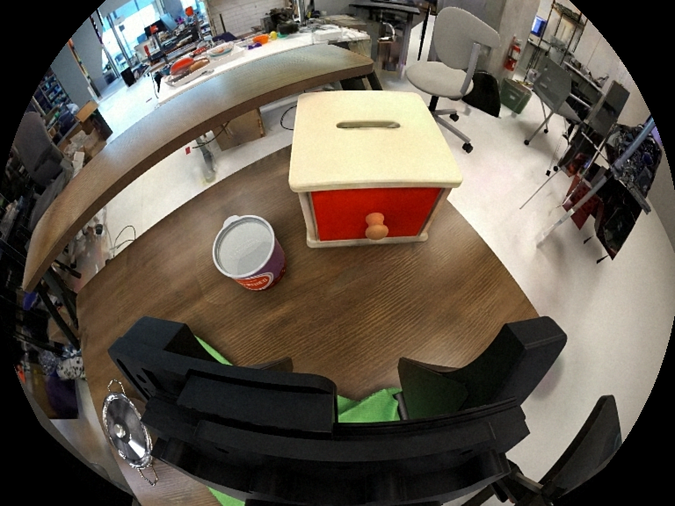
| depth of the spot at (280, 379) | 0.04 m |
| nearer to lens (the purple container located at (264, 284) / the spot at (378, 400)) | The spot at (378, 400) |
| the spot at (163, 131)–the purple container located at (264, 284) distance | 0.22 m |
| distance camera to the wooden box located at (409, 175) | 0.17 m |
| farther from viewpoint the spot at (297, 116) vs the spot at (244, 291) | The spot at (244, 291) |
